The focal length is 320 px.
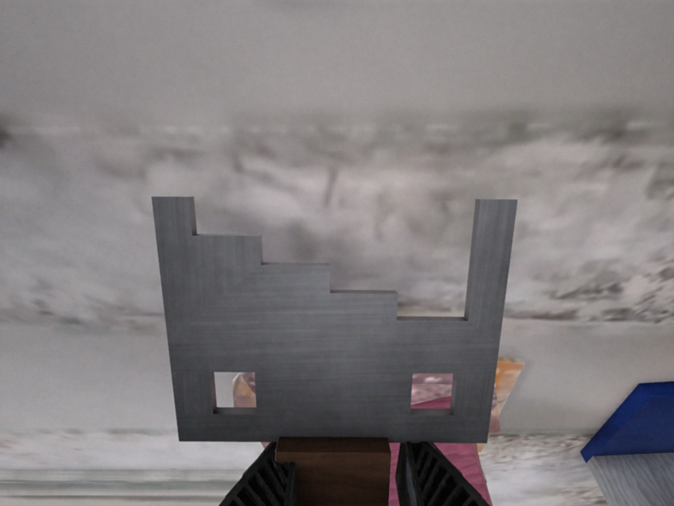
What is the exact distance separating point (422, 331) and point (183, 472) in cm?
31.7

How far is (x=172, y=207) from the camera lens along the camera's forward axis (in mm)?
84

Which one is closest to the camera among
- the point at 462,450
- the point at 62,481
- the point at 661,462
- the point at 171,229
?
the point at 171,229

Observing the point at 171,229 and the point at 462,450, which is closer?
the point at 171,229

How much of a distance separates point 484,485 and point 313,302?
0.149 metres

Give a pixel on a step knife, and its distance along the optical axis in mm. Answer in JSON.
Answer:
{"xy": [266, 315], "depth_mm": 90}

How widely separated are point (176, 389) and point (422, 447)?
3.02 inches

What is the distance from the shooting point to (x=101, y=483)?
0.297m

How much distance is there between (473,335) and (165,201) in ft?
0.304

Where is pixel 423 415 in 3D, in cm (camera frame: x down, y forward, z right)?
(5.0, 9.7, 2.6)

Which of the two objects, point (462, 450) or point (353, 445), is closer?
point (353, 445)

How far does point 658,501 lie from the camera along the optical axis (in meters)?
0.228

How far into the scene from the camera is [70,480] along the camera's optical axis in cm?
29.2

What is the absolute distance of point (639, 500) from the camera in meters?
0.229

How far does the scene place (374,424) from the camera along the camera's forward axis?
3.86 inches

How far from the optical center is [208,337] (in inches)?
3.62

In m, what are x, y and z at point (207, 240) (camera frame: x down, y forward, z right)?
(-0.003, 0.086, -0.035)

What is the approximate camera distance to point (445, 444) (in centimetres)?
18.1
